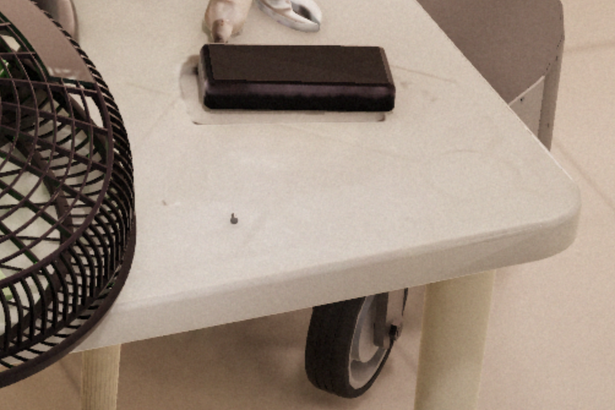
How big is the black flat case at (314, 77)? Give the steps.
True size ≈ 14.9 cm
Opposite edges: (198, 76), (393, 78)
Apparent size = √((393 - 198)² + (78 - 76)²) = 195 px
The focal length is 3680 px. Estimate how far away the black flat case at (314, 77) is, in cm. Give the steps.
Depth = focal length · true size / apparent size = 3680 · 14.9 / 195 = 281.2 cm
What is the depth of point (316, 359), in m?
3.71
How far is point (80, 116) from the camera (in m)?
2.75
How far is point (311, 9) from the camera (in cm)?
293.8
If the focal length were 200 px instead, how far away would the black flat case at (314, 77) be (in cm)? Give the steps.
Depth = focal length · true size / apparent size = 200 · 14.9 / 195 = 15.3 cm
